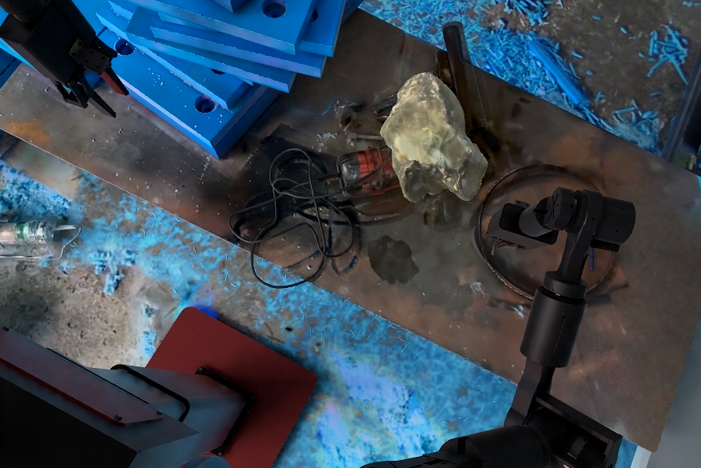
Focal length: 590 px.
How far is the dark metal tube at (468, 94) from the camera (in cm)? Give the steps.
Physical span ≈ 25.8 cm
Edge pixels: (451, 21), (478, 135)
Apparent span = √((478 − 451)² + (135 − 21)²) = 117 px
Depth = focal length × physical span / apparent span = 590 × 25.8 / 117 = 130.1 cm
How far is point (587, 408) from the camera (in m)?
1.155
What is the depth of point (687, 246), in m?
1.271
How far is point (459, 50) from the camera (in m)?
1.274
